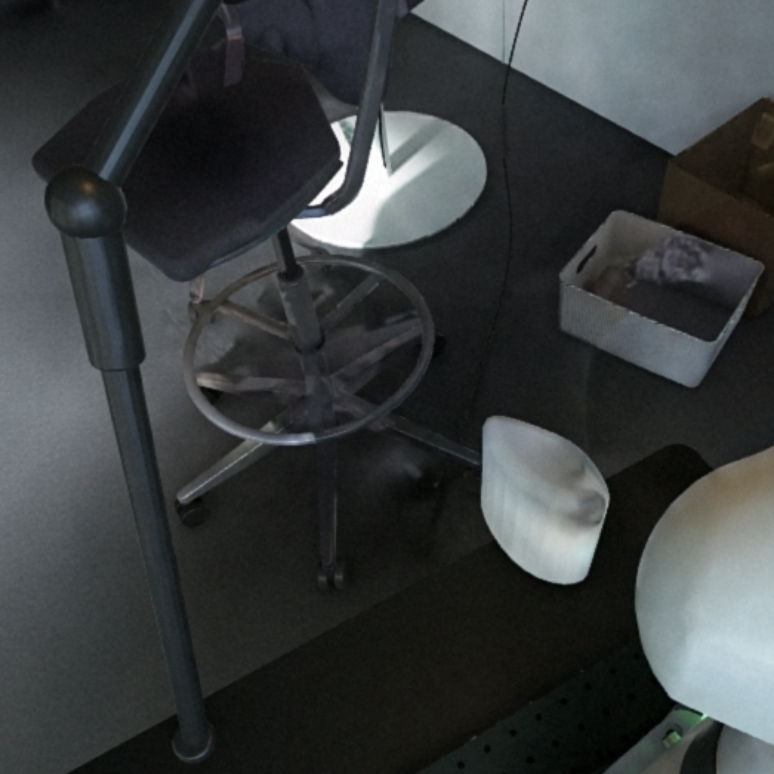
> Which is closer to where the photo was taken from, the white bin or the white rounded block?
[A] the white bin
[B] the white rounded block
[B] the white rounded block
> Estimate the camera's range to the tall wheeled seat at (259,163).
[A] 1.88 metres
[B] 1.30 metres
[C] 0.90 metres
[B] 1.30 metres
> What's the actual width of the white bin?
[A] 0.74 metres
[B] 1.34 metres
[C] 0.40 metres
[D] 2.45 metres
[C] 0.40 metres
